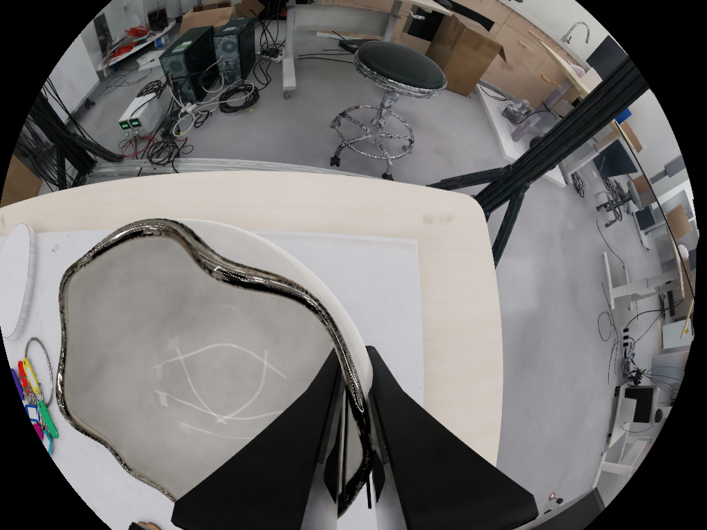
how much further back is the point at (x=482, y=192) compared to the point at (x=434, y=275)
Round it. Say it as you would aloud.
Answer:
Seventy-four centimetres.
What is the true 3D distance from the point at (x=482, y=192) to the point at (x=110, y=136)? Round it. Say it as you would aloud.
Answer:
Two hundred seven centimetres.
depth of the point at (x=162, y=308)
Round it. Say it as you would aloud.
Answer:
Eleven centimetres.
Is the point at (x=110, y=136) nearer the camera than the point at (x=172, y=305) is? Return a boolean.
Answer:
False
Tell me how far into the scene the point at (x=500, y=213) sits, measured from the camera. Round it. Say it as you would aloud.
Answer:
One hundred thirteen centimetres.
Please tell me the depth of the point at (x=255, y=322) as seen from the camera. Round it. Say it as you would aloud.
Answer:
Thirteen centimetres.
